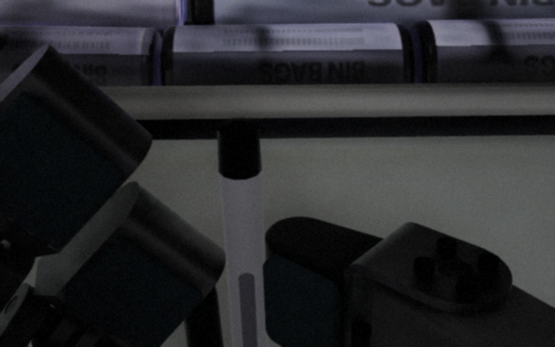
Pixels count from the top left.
How far is pixel column 87, row 132 from me, looking through this camera? Answer in centimetres. Reply in plain English.
Roughly 10.3 centimetres.
Let me know the depth of pixel column 303, row 262. Answer in centimetres. Reply in plain English.
Close to 12.0 centimetres.
Depth check: is pixel column 131, row 183 in front of pixel column 317, row 122 from the camera's point of view? (Y/N)
Y.
Does pixel column 1, row 88 or pixel column 309, row 131 sit farther from the camera? Reply in plain English.
I think pixel column 309, row 131.
How far is pixel column 309, row 131 away from pixel column 303, row 262? Answer in centimetres. Reply in plain English.
Estimated: 3.7 centimetres.
